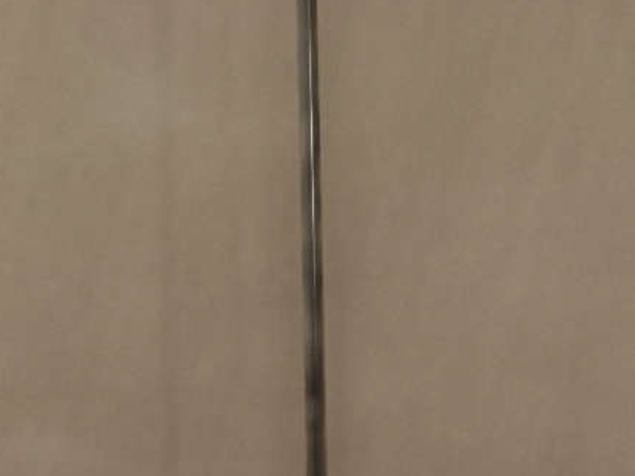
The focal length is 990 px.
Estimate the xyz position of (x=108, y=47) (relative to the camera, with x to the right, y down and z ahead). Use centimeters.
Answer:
(-3.6, -3.3, 17.4)

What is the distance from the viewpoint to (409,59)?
174 millimetres

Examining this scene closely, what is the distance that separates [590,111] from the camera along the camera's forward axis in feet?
0.567

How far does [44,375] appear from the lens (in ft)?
0.544

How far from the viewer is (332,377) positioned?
0.544 feet

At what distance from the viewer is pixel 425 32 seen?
0.573 ft

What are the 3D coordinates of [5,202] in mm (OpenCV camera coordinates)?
(-54, -6, 170)

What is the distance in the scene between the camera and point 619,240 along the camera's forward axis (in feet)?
0.556

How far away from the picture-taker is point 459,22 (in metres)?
0.175

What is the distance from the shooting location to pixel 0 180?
0.171 meters

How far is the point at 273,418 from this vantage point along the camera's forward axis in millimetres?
165

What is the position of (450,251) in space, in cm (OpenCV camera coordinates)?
(2.3, 0.3, 16.9)
